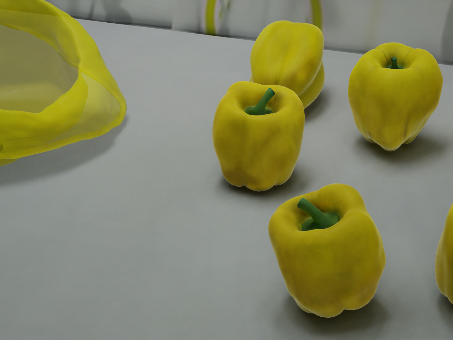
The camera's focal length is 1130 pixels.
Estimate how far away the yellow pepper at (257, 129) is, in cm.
91.5
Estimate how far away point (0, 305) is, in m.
0.784
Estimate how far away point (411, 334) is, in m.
0.743
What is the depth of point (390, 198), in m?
0.898
